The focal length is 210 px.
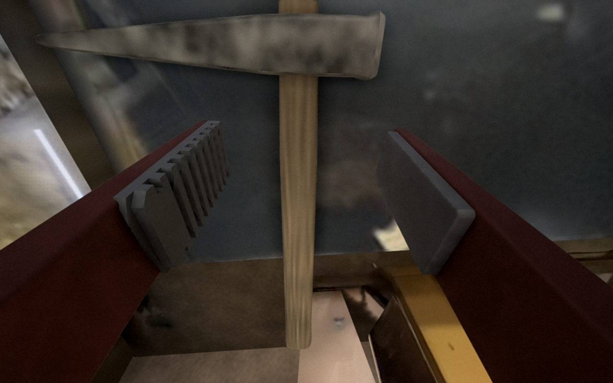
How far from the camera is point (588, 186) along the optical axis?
16.8 cm

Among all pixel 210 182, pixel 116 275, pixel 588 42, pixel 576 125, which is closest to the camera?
pixel 116 275

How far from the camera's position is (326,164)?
0.525 ft

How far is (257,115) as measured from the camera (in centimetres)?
14.5

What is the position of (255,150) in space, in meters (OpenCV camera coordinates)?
(-0.037, -0.030, 0.156)

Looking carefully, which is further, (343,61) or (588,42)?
(588,42)

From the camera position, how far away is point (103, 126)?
0.487 ft

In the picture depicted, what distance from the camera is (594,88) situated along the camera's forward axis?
139 millimetres

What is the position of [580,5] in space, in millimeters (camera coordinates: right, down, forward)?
(155, -105, 121)

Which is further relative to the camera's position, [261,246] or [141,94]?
[261,246]

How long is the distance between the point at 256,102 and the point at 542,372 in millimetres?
154

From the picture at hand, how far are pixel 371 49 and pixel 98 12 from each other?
15.5 centimetres

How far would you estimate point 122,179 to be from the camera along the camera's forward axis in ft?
0.127

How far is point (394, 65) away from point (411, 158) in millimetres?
110

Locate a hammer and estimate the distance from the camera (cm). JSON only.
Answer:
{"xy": [223, 42], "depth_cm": 10.4}

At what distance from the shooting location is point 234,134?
0.151 meters

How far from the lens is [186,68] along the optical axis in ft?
0.438

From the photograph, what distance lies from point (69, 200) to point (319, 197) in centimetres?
17.5
